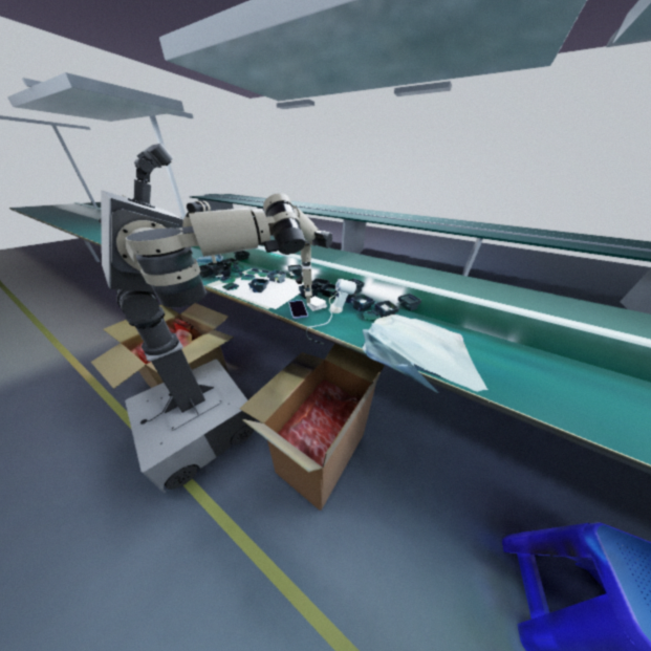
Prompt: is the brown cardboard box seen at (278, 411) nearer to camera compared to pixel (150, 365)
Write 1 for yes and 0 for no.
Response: 1

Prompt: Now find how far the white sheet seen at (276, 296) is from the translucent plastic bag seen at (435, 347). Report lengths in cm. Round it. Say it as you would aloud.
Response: Eighty-six centimetres

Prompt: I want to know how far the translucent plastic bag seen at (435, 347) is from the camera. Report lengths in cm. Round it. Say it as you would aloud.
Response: Eighty-two centimetres

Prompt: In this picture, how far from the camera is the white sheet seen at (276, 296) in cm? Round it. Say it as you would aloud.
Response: One hundred twenty-six centimetres

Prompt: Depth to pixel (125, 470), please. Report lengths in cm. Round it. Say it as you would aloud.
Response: One hundred twenty centimetres

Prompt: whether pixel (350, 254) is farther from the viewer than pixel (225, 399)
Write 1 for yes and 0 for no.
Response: 1

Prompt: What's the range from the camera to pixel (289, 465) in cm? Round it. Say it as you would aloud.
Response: One hundred centimetres

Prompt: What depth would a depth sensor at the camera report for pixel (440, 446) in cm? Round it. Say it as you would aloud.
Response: One hundred thirty-five centimetres

